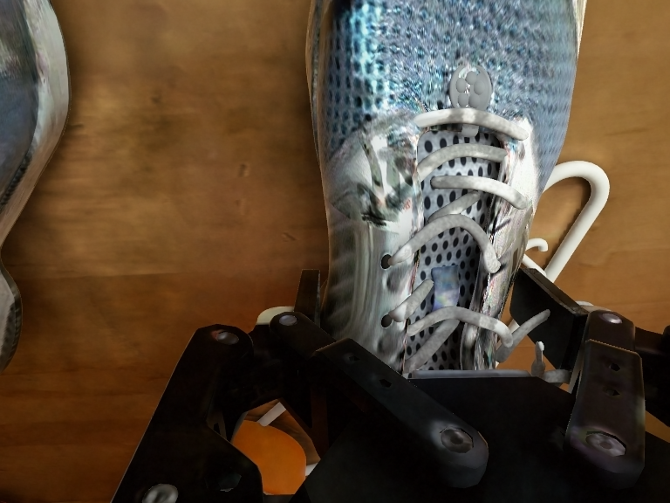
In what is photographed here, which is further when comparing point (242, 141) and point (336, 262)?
point (242, 141)

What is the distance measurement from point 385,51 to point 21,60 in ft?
0.42

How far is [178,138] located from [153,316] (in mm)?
122

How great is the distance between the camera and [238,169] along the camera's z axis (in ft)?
0.64

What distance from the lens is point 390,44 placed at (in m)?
0.11

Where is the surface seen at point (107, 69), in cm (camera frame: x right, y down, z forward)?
(-9.8, -7.9, 16.9)

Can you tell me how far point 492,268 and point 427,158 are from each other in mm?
39

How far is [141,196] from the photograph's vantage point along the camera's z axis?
0.667 ft

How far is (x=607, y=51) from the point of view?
0.553 ft

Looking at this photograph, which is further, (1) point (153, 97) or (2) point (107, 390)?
(2) point (107, 390)

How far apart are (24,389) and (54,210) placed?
16.9cm

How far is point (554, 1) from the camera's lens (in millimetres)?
107

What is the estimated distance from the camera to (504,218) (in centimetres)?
12.5

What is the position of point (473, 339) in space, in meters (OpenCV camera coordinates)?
(0.043, 0.027, 0.122)

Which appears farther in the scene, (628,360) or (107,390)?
(107,390)

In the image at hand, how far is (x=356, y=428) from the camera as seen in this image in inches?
3.17

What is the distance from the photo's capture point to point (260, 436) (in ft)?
0.98
